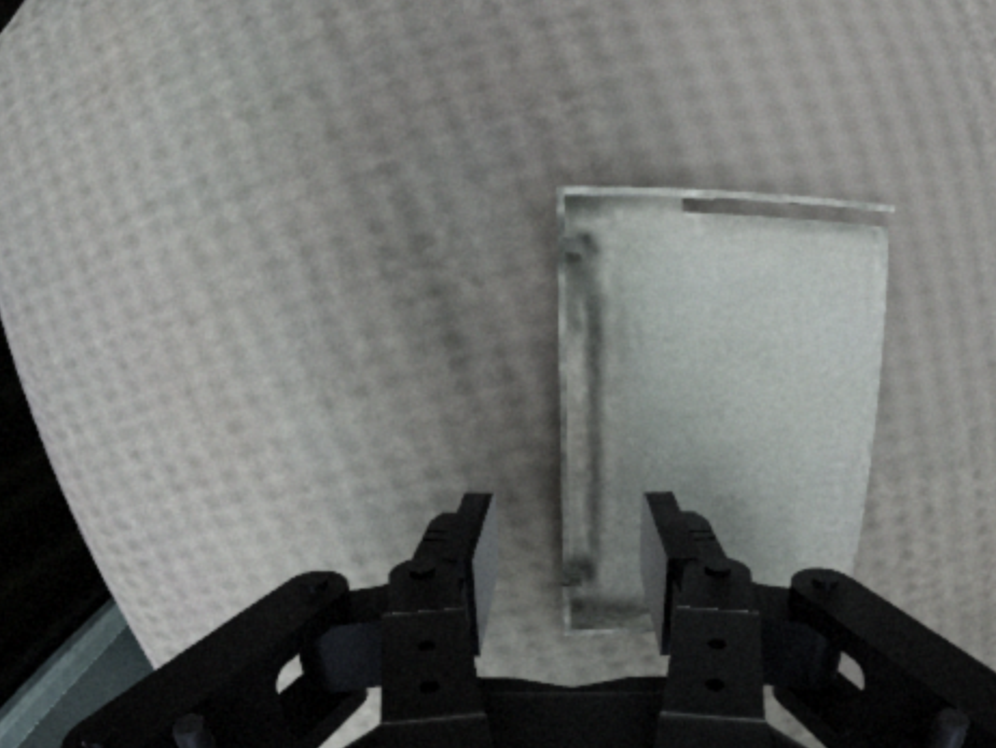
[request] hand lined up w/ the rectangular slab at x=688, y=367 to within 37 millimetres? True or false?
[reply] False.
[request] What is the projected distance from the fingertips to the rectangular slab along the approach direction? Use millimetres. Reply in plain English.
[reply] About 55 millimetres.
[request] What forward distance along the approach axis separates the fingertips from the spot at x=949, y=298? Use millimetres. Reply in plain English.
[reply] Roughly 57 millimetres.
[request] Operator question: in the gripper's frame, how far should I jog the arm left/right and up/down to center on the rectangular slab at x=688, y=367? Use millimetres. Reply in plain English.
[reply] Shift 36 millimetres right and 30 millimetres up.
